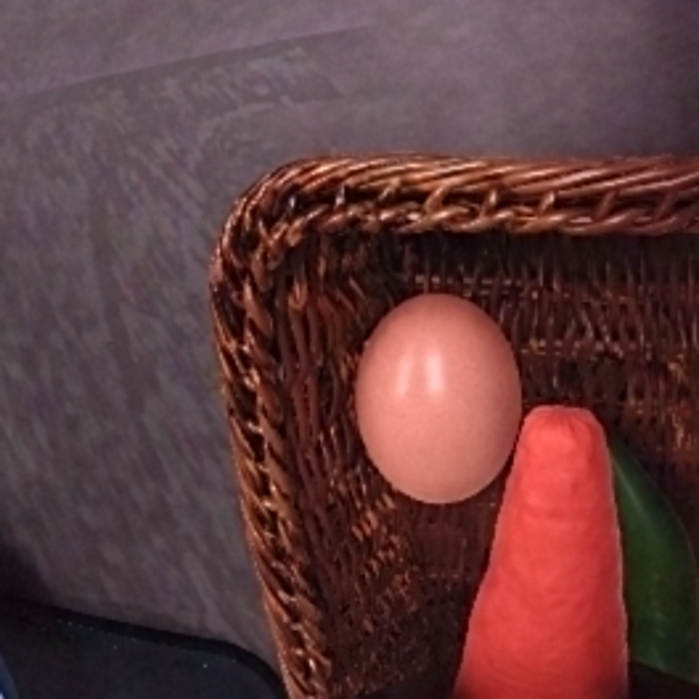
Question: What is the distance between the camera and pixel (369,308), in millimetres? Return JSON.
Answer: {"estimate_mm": 202}

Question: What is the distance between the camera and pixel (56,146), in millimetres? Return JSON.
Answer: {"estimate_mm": 239}

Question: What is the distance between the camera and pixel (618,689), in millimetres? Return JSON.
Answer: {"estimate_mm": 120}

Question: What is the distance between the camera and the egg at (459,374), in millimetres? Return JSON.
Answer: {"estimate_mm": 173}

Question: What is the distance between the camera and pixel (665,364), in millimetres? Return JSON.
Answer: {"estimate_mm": 203}

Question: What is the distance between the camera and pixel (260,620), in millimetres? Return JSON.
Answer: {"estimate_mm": 299}

